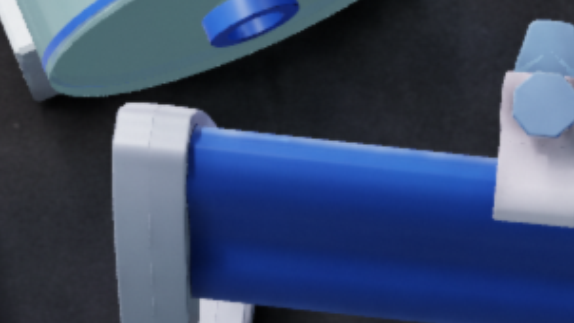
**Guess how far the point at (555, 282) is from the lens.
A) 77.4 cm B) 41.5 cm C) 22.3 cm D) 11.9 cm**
A

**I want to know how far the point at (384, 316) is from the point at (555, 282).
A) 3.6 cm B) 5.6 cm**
B

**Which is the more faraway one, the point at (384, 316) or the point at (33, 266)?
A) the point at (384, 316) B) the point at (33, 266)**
B

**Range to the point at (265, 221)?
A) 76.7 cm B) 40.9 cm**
A

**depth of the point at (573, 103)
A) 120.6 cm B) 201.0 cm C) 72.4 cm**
C

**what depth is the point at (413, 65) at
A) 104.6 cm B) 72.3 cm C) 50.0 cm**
A

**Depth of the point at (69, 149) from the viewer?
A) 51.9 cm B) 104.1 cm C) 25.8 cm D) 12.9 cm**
B

